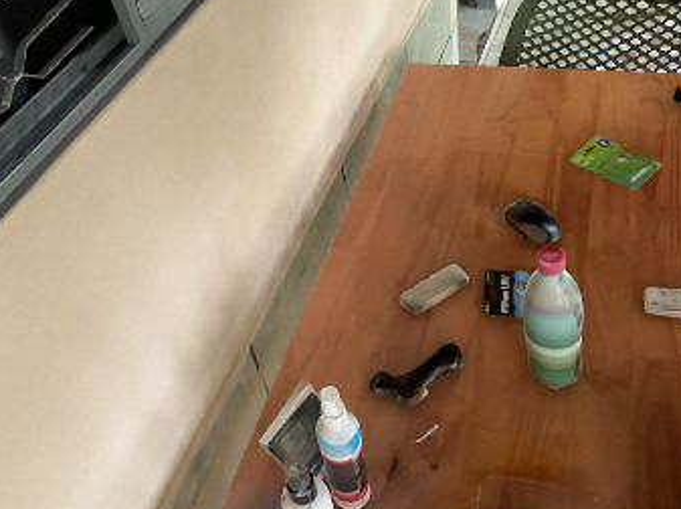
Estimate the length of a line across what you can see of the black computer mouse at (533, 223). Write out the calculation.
Actual size ≈ 8.3 cm
Opposite edges: (513, 203), (552, 242)
Size in pixels = √((552 − 513)² + (242 − 203)²) = 55 px
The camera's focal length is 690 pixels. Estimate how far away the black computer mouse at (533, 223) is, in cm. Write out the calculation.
Distance = focal length × actual size ÷ size in pixels = 690 × 8.3 ÷ 55 = 104.1 cm
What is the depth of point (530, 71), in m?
1.376
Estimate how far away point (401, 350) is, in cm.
95.4
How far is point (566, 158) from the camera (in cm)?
117.4
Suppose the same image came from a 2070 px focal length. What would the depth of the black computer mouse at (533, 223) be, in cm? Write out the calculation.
Distance = focal length × actual size ÷ size in pixels = 2070 × 8.3 ÷ 55 = 312.4 cm
